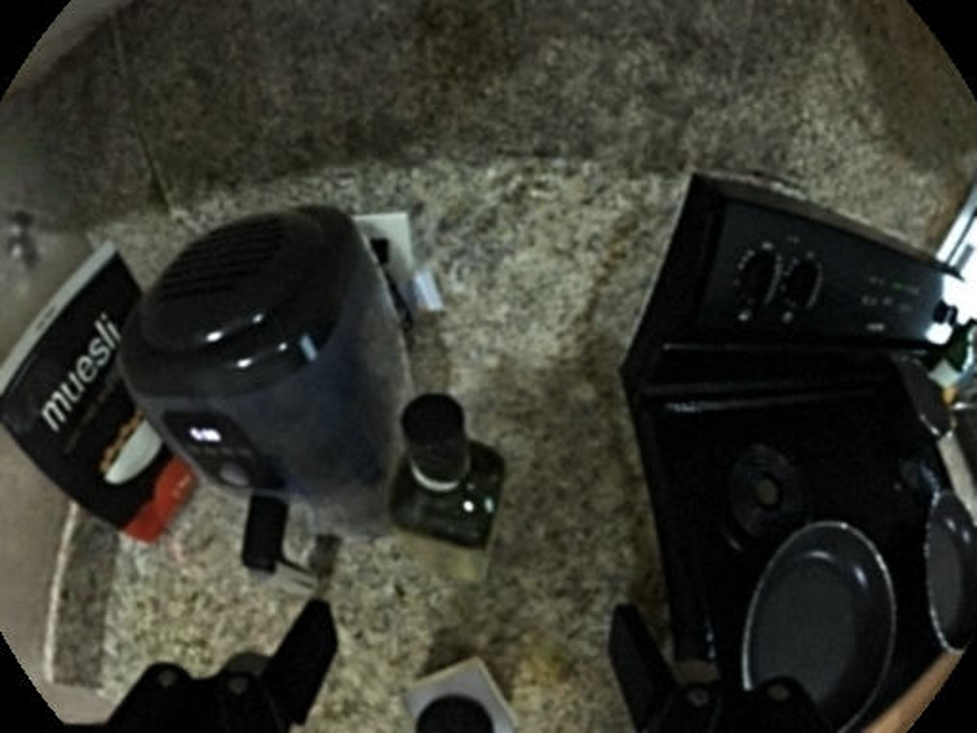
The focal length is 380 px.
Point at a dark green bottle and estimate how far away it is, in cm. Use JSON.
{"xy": [416, 506], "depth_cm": 21.8}
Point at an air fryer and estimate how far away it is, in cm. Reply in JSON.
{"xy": [262, 399], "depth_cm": 20.7}
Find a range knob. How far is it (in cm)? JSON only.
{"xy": [808, 279], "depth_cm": 31.2}
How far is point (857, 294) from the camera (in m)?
0.334
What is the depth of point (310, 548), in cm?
40.1
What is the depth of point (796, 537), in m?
0.313
